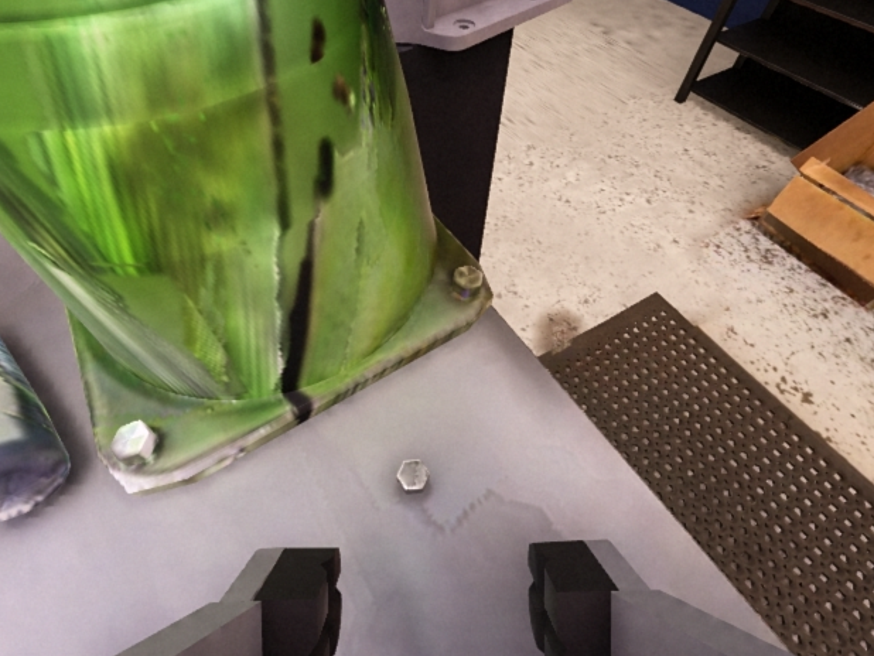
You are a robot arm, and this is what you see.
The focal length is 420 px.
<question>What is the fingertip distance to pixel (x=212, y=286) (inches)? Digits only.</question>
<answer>3.4</answer>
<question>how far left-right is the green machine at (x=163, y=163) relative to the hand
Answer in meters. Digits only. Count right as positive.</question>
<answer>-0.055</answer>
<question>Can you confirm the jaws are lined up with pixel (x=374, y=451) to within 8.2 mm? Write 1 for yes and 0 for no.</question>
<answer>0</answer>
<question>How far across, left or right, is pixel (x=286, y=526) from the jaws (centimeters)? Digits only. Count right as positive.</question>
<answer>-4.7</answer>
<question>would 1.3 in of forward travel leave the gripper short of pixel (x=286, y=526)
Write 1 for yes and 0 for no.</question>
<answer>1</answer>
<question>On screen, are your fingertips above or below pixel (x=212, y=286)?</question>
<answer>below</answer>
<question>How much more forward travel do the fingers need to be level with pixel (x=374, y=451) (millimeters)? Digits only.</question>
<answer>68</answer>
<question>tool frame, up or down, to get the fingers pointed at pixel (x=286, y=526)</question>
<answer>down</answer>
